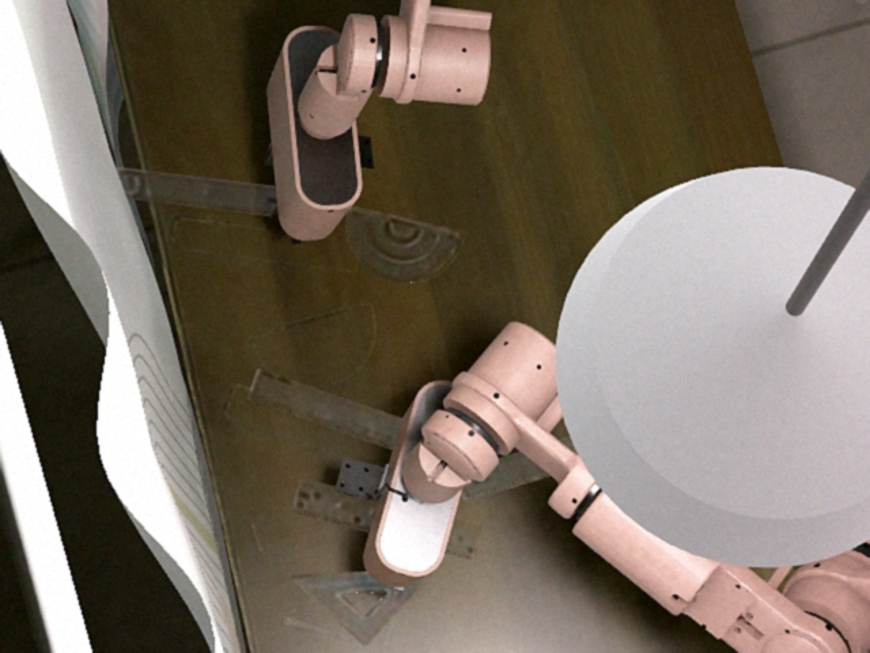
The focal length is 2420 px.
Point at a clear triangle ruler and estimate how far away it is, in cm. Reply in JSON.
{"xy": [366, 626], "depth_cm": 200.9}
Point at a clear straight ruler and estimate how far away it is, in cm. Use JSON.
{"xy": [292, 396], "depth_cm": 205.9}
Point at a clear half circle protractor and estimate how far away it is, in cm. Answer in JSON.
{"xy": [389, 259], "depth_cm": 209.3}
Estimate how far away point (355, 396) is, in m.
2.063
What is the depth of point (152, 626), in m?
2.748
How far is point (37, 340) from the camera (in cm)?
283.1
